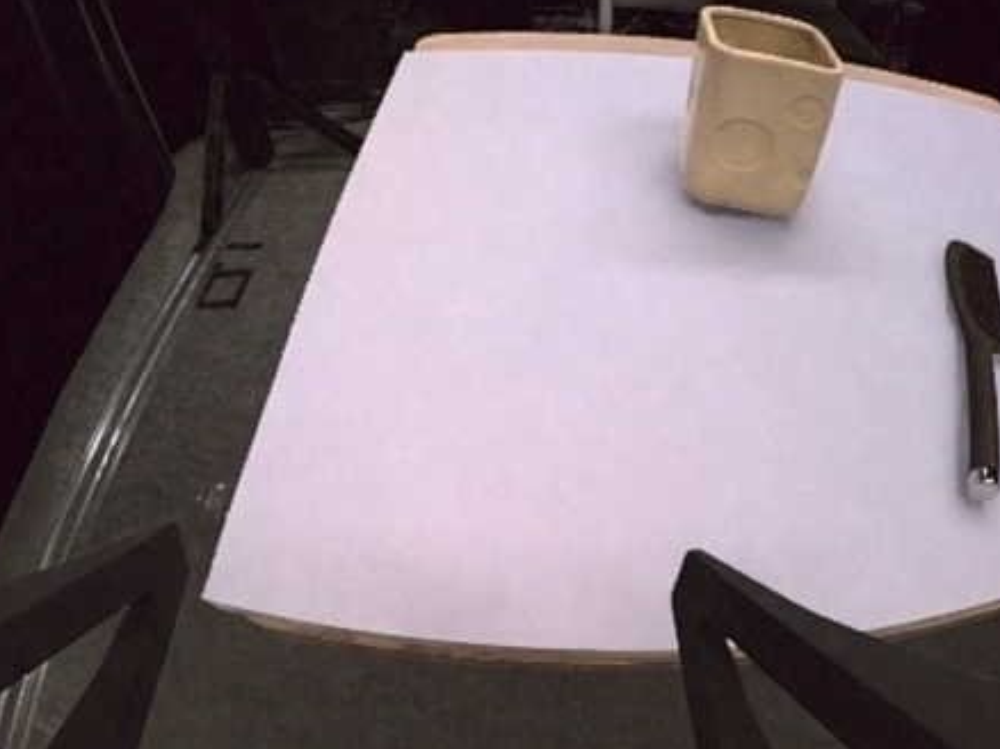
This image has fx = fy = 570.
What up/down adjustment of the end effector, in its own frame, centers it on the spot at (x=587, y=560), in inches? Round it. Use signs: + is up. -3
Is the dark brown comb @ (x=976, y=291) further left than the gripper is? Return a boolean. False
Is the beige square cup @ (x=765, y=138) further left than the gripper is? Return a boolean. False
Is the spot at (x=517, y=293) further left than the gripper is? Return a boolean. False
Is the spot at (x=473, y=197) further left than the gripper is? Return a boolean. False
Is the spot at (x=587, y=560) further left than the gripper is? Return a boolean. False
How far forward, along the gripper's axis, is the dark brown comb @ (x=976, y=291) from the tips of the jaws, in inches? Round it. 7
